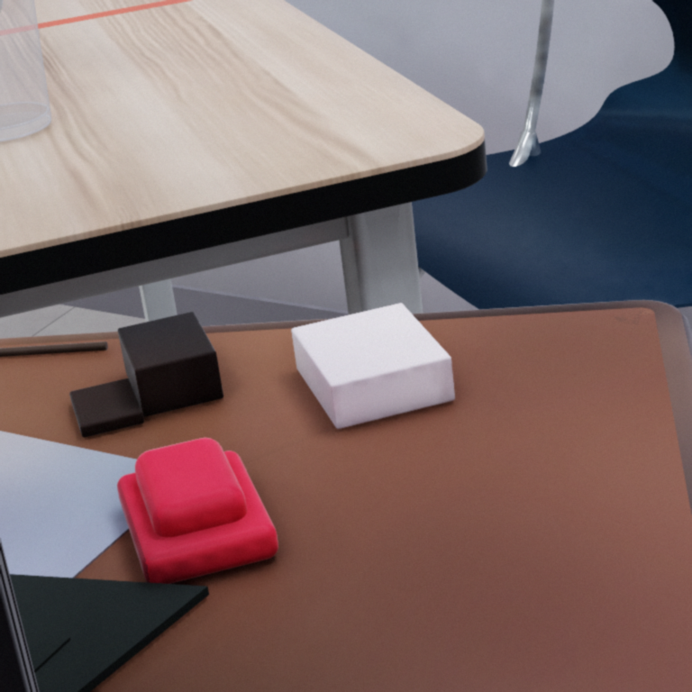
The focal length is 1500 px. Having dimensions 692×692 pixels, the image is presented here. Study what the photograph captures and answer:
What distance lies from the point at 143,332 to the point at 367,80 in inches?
18.61

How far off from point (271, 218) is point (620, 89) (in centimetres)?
91.2

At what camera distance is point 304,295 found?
2.382m

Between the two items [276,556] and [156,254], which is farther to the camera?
[156,254]

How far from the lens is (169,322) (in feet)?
1.929

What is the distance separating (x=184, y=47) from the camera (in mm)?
1156

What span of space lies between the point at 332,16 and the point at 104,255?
1.383 m

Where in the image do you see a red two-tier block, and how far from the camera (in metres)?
(189, 512), 0.458 metres

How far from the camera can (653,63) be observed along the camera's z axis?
1899 mm

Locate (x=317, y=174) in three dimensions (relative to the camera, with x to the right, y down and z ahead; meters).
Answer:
(-0.016, -0.097, 0.848)

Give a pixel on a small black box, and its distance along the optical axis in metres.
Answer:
(163, 379), 0.557 metres

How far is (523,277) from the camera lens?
4.390 feet

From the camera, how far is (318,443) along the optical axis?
528mm

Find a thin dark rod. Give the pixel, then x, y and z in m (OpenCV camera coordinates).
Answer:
[18,351], at (-0.136, 0.002, 0.623)

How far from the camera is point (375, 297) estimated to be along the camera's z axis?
941 millimetres

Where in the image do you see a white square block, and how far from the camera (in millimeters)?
(384, 363), 538 millimeters

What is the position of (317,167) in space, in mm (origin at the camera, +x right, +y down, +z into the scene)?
(-16, -102, 859)

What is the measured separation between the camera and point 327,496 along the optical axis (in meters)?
0.495

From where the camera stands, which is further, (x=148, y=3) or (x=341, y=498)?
(x=148, y=3)

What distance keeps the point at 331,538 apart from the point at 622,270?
0.932 m

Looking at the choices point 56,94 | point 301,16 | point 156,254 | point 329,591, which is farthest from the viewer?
point 301,16
